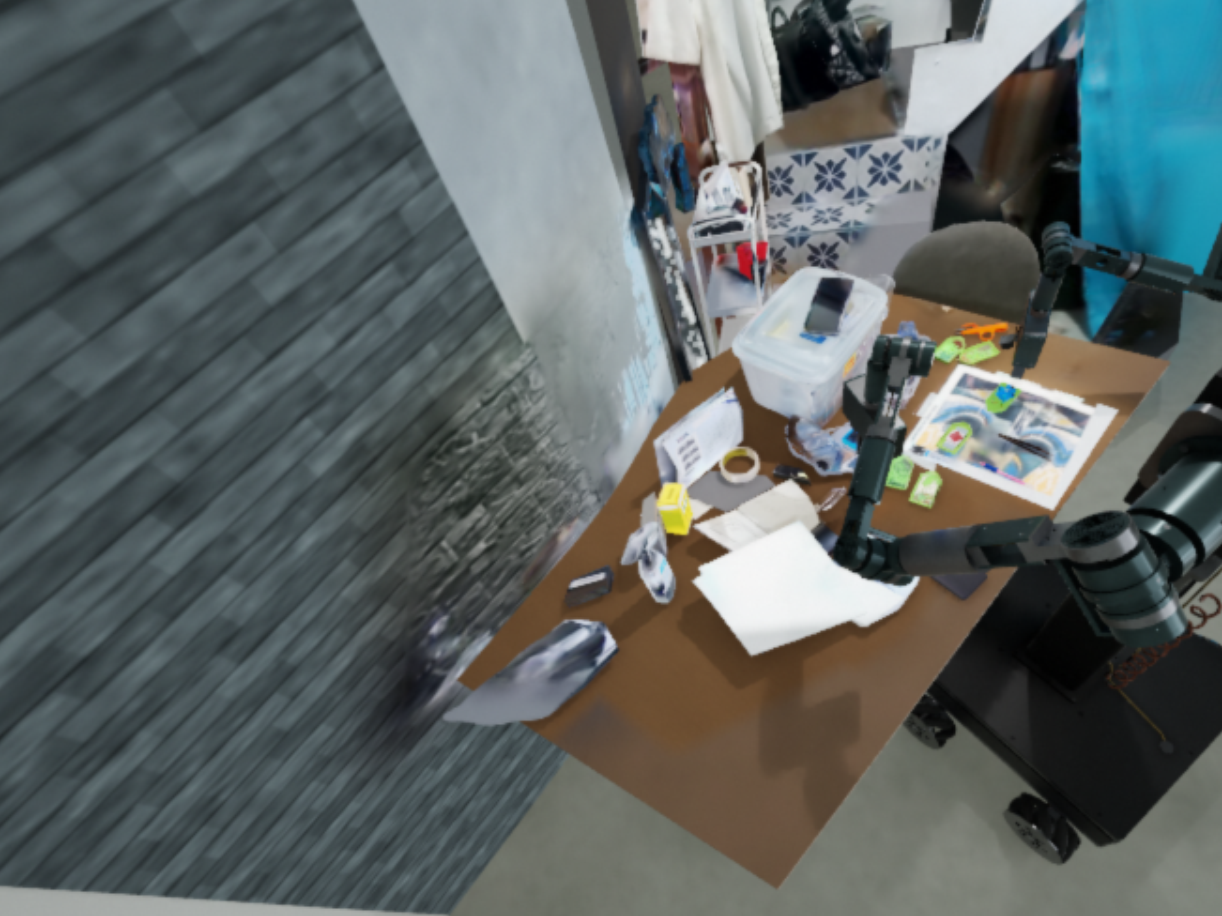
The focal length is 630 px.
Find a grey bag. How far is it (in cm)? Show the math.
Pixel: (580, 641)
Opposite edges: (484, 724), (606, 627)
Size in the image = sqrt((606 - 484)**2 + (724 - 627)**2) = 156 px
True size ~ 30.7 cm
Depth = focal length * true size / size in the image = 630 * 30.7 / 156 = 124.0 cm
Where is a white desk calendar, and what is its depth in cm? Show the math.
Pixel: (712, 427)
Opposite edges: (659, 474), (739, 405)
Size in the image = sqrt((739 - 659)**2 + (474 - 405)**2) = 106 px
True size ~ 24.8 cm
Depth = focal length * true size / size in the image = 630 * 24.8 / 106 = 147.4 cm
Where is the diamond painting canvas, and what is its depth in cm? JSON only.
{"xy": [1053, 415], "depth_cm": 142.5}
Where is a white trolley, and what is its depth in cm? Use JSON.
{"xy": [721, 297], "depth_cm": 197.4}
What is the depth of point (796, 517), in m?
1.408
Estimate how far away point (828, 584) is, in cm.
127.2
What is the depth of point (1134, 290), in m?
2.075
